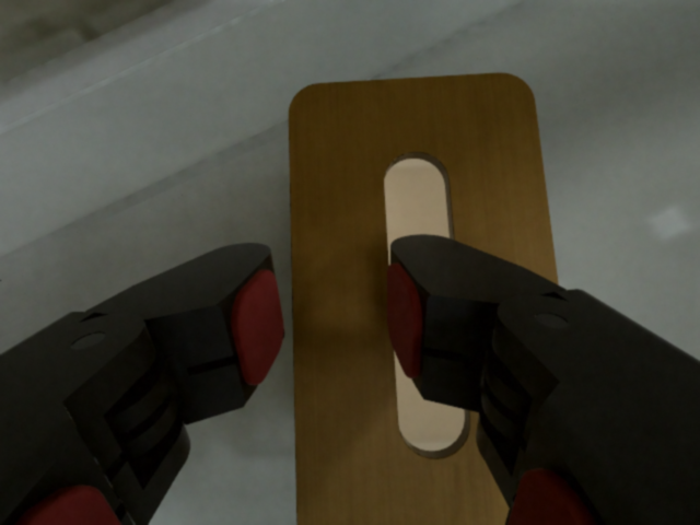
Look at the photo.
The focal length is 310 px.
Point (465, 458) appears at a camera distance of 13.4 centimeters.
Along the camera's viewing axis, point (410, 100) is 15.5 centimeters out.
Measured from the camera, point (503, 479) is 7.1 centimeters away.
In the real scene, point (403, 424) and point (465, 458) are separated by 10.0 centimeters, point to point.
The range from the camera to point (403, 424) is 22.7 centimeters.
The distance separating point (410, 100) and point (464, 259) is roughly 9.8 centimeters.
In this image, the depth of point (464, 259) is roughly 9.9 centimeters.
